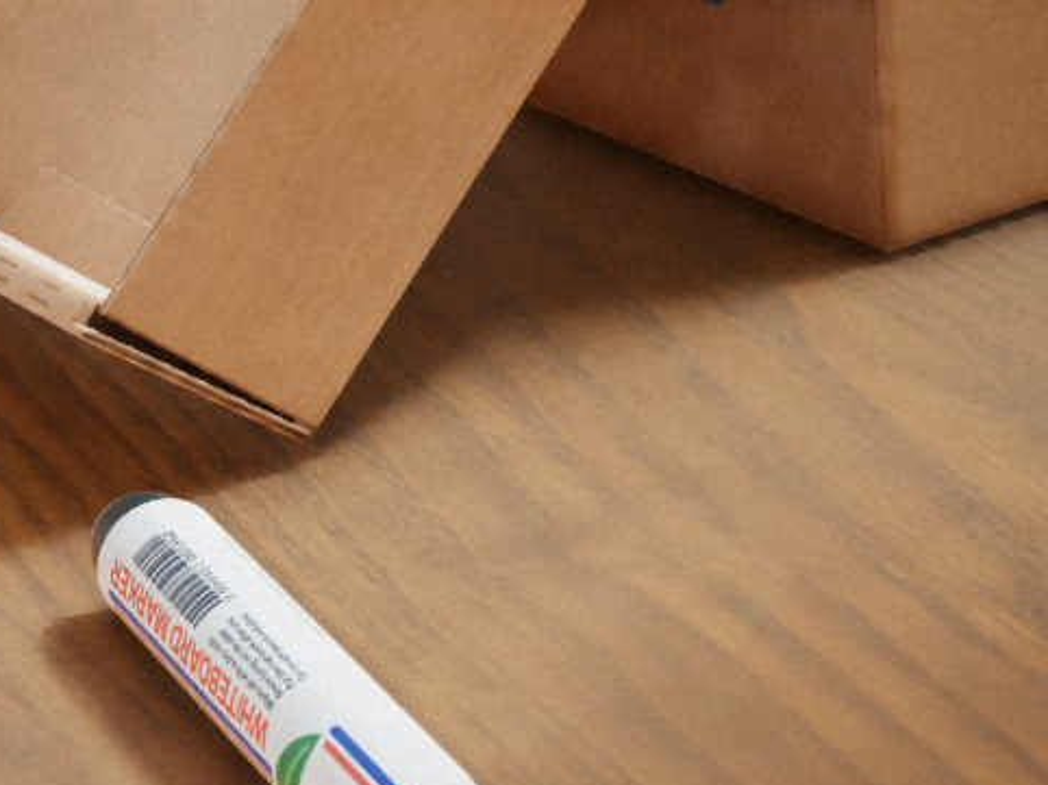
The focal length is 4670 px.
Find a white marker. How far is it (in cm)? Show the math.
Pixel: (320, 716)
Endpoints: (248, 758), (349, 656)
Size in pixels = sqrt((349 - 248)^2 + (758 - 656)^2) = 144 px
Physical size ≈ 1.6 cm
Depth = focal length * physical size / size in pixels = 4670 * 1.6 / 144 = 51.9 cm
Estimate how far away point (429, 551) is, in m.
0.564
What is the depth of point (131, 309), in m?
0.569
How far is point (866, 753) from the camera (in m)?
0.506
